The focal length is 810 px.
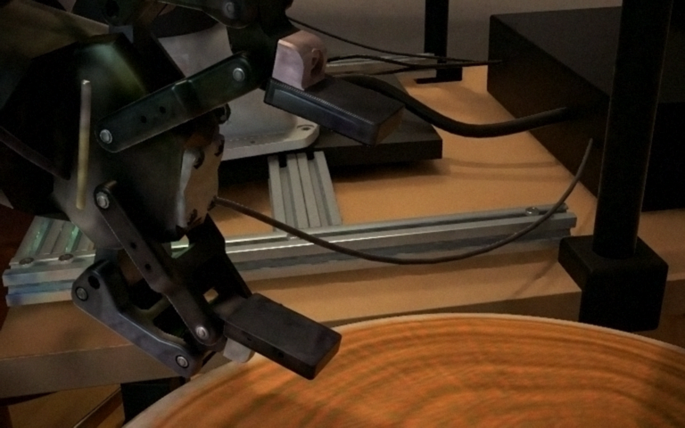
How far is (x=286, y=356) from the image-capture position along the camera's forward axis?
0.279 metres

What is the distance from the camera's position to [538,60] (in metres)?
0.809

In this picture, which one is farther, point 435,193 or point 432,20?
point 432,20

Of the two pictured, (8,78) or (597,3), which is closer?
(8,78)

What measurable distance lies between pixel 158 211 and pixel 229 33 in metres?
0.072

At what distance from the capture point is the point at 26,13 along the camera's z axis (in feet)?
0.901

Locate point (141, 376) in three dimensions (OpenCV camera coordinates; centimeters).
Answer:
(-13.5, 10.9, 54.4)

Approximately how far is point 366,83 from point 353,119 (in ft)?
1.826

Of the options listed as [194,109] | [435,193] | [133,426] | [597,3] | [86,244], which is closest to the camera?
[194,109]

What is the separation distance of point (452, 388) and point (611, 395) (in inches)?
2.61

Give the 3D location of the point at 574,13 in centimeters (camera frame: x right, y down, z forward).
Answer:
(26.9, -23.2, 93.9)

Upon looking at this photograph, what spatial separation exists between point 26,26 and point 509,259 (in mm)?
429

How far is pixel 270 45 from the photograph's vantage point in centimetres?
23.6

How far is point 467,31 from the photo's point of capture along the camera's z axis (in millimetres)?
1523

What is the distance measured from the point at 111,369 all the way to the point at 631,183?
0.370m

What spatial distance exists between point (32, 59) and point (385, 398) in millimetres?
191

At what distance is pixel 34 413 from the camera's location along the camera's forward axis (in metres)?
1.630

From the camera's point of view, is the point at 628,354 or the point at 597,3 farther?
the point at 597,3

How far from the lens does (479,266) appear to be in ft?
1.995

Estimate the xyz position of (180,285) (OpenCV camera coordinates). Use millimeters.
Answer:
(-57, 25, 284)

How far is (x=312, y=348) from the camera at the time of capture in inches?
11.16

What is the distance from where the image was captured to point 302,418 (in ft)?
1.086

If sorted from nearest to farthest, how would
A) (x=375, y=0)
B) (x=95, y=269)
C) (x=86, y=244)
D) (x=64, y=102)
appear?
(x=64, y=102)
(x=95, y=269)
(x=86, y=244)
(x=375, y=0)
